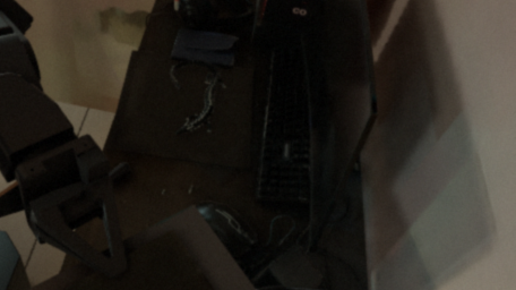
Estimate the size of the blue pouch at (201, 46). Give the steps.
Actual span ≈ 14.0 cm
Endpoints: (175, 42), (235, 53)
Apparent span = √((235 - 175)² + (53 - 42)²) = 61 px
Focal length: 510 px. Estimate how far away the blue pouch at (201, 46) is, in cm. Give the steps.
Distance from the camera = focal length · actual span / apparent span = 510 · 14.0 / 61 = 117.0 cm
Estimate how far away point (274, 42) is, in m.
1.217
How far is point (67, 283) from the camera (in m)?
0.411
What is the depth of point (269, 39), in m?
1.210
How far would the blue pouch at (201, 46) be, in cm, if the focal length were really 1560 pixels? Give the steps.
Distance from the camera = focal length · actual span / apparent span = 1560 · 14.0 / 61 = 358.0 cm
